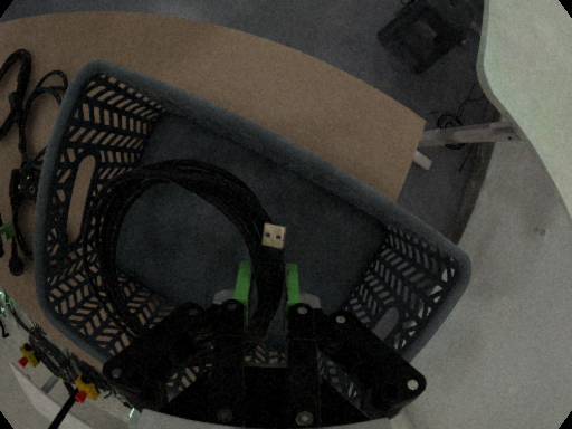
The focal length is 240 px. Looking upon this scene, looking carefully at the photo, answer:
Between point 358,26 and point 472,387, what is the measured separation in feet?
6.396

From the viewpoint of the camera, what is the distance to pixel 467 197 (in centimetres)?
120.2

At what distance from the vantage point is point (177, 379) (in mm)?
165

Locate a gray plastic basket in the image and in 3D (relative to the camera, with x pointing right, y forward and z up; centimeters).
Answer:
(326, 213), at (4.2, 24.5, 0.1)

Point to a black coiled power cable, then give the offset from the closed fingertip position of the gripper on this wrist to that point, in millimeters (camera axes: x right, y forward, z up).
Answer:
(27,189), offset (-342, 32, 75)

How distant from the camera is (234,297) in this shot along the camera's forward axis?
117 mm

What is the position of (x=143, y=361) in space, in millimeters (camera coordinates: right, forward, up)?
(-56, 70, -58)

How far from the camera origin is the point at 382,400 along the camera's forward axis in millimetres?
65

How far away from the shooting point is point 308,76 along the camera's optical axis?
8.74 inches

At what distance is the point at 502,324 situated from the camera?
2.340 feet

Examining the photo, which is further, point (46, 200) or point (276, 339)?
point (276, 339)

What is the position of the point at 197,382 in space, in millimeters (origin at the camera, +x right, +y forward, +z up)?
(-34, 70, -64)

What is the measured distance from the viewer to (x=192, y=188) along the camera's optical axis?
5.04 inches

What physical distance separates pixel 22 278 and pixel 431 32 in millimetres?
2031

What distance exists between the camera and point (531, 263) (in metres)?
0.675

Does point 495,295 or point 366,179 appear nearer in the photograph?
point 366,179

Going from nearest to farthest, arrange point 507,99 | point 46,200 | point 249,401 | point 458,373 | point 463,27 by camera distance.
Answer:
point 249,401 → point 46,200 → point 507,99 → point 463,27 → point 458,373

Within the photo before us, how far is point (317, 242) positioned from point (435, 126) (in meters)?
1.290
